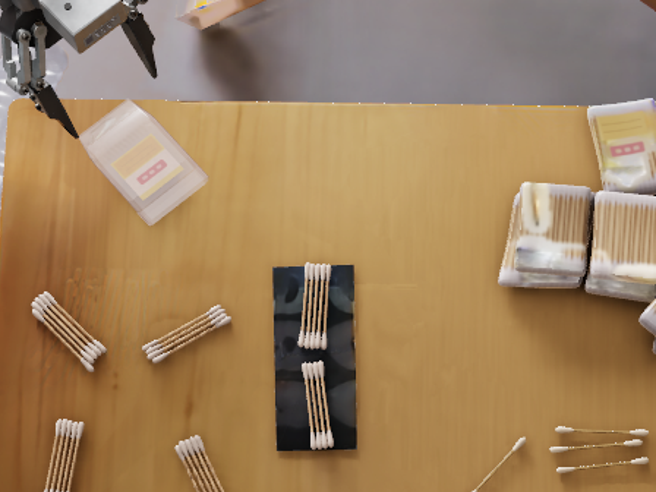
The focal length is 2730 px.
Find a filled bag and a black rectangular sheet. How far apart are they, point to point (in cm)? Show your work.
Filled bag: at (551, 254), depth ≈ 206.3 cm
Black rectangular sheet: at (340, 293), depth ≈ 209.1 cm
Offset in the image plane ≈ 16.0 cm
Depth offset = 209.1 − 206.3 = 2.8 cm
Total distance = √(offset in the image plane² + depth offset²) = √(16.0² + 2.8²) = 16.2 cm
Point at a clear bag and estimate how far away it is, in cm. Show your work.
Position in the image: (141, 138)
Edges: (103, 116), (180, 203)
Apparent span = √((180 − 103)² + (203 − 116)²) = 116 px
Real span ≈ 9.4 cm
Depth = focal length × real span / apparent span = 2730 × 9.4 / 116 = 221.2 cm
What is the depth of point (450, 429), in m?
2.05
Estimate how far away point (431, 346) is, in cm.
207.6
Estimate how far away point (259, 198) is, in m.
2.12
